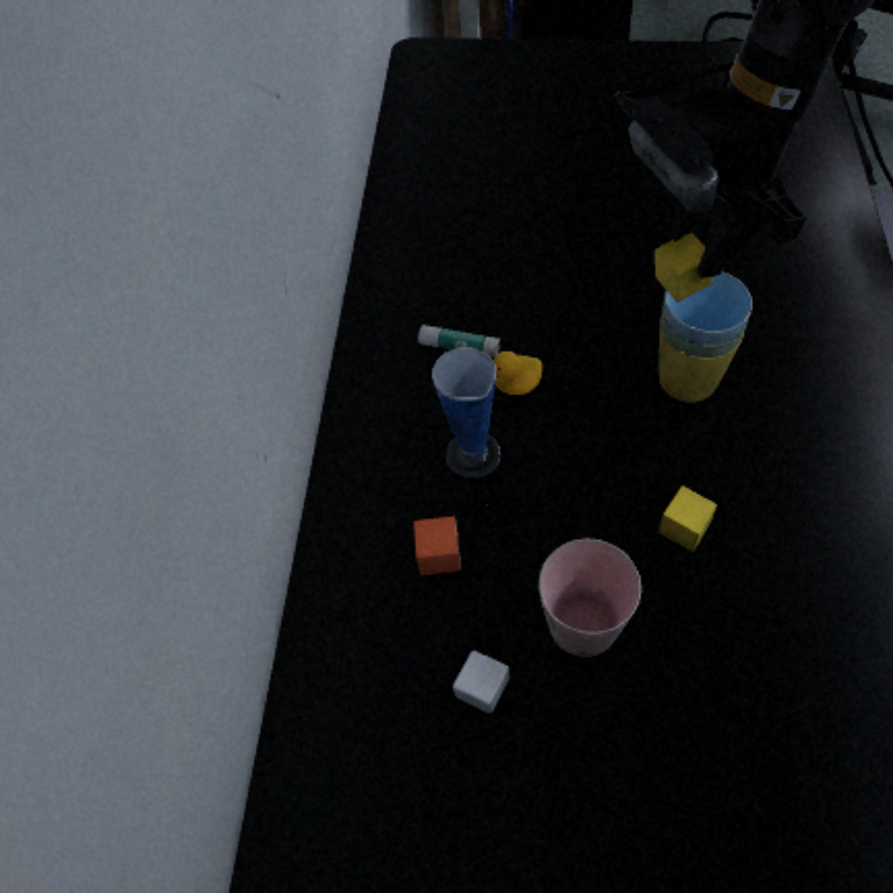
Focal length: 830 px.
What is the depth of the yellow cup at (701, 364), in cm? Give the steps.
True size ≈ 6.2 cm
Edges: (659, 358), (726, 369)
Size in pixels = √((726 - 659)² + (369 - 358)²) = 68 px
Depth = focal length × true size / size in pixels = 830 × 6.2 / 68 = 75.7 cm
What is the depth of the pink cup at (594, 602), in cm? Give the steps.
True size ≈ 8.8 cm
Edges: (573, 539), (609, 646)
Size in pixels = √((609 - 573)² + (646 - 539)²) = 113 px
Depth = focal length × true size / size in pixels = 830 × 8.8 / 113 = 64.6 cm
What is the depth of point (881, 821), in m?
0.606
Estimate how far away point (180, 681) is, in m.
0.503
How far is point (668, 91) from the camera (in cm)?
108.4
